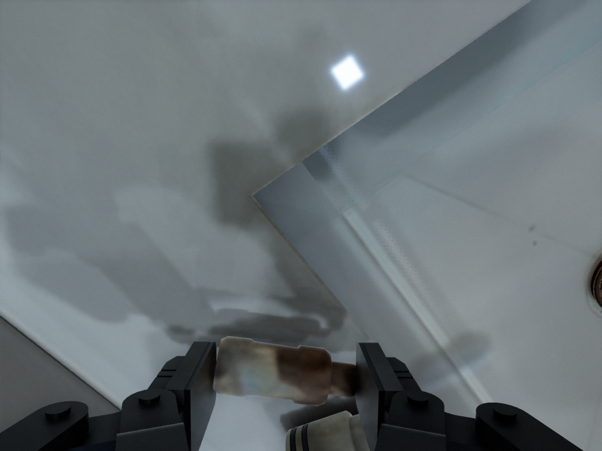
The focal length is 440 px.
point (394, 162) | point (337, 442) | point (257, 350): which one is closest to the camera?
point (257, 350)

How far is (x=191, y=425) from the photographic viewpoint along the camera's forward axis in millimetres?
112

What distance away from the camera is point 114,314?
0.159 m

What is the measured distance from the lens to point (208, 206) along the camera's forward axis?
142mm

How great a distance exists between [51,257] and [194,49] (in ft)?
0.279

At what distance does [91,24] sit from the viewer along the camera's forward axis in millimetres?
119

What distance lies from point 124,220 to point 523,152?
247mm

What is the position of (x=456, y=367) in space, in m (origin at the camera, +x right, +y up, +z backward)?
(0.126, -0.115, -0.356)

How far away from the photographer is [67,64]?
123 millimetres

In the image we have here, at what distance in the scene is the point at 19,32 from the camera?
0.119m

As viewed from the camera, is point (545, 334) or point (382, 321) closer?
point (382, 321)

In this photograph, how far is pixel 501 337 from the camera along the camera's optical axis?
13.57 inches

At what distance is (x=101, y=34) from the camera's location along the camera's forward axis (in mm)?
120

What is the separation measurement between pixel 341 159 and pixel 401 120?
0.143 feet

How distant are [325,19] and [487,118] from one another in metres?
0.186

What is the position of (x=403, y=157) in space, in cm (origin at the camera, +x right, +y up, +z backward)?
(6.5, 4.3, -27.9)

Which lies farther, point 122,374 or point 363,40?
point 122,374
